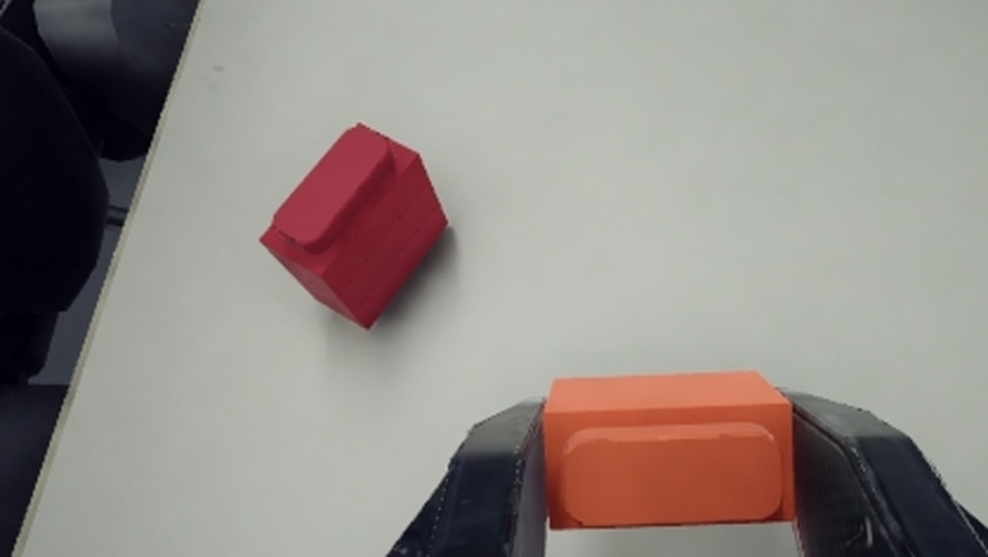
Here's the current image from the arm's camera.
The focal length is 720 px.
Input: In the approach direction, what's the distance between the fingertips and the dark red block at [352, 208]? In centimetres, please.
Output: 4.0 centimeters
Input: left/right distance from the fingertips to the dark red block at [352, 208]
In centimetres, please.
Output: left by 5.4 centimeters
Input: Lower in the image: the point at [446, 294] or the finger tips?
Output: the finger tips
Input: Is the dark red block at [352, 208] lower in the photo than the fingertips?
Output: no
